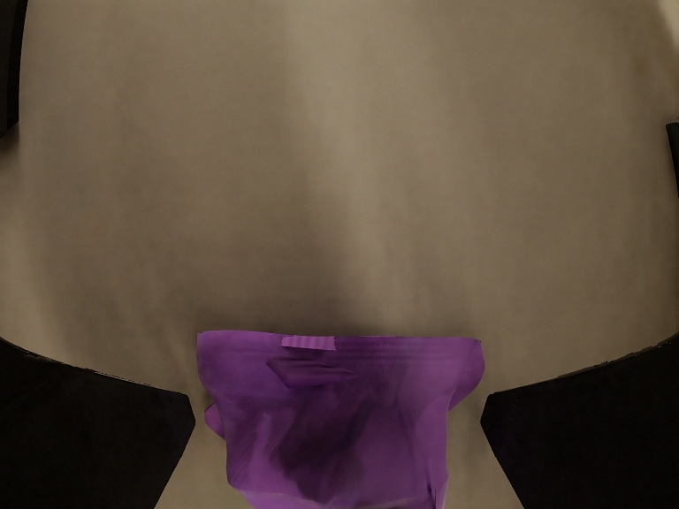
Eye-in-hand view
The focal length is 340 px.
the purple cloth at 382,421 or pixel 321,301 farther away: pixel 321,301
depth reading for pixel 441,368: 2.8 in
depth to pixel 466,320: 3.6 in
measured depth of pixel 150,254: 3.5 in
